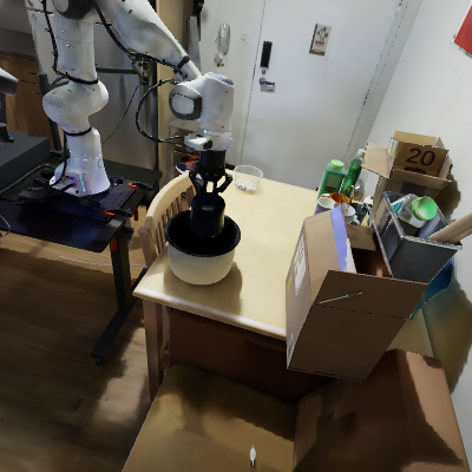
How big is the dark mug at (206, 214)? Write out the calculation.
Actual size ≈ 13.1 cm
Opposite edges: (205, 237), (209, 192)
Apparent size = √((209 - 205)² + (237 - 192)²) = 45 px
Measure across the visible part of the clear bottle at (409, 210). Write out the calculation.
Actual size ≈ 8.5 cm
Opposite edges: (403, 197), (416, 227)
Apparent size = √((416 - 403)² + (227 - 197)²) = 33 px
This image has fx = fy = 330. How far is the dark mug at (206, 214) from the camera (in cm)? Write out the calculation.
Depth = focal length × actual size / apparent size = 330 × 13.1 / 45 = 96.1 cm
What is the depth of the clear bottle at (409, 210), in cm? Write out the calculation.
Depth = focal length × actual size / apparent size = 330 × 8.5 / 33 = 85.0 cm
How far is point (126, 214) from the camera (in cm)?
123.1
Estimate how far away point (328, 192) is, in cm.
151.2
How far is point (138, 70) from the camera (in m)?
1.57
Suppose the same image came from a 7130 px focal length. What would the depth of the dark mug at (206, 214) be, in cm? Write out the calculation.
Depth = focal length × actual size / apparent size = 7130 × 13.1 / 45 = 2075.6 cm
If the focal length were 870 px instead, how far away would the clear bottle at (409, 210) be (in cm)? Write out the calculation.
Depth = focal length × actual size / apparent size = 870 × 8.5 / 33 = 224.1 cm
